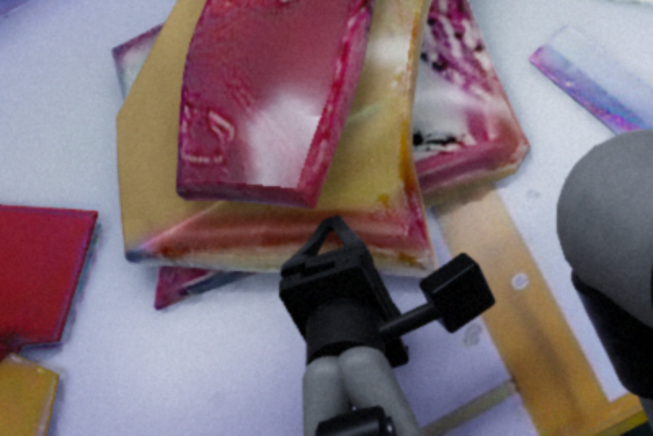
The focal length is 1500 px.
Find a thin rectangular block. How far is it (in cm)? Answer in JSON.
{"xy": [588, 62], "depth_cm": 118.8}
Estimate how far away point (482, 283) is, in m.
1.07
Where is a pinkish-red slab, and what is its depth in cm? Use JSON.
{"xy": [307, 20], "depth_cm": 119.7}
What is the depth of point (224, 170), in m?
1.18
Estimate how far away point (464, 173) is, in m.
1.18
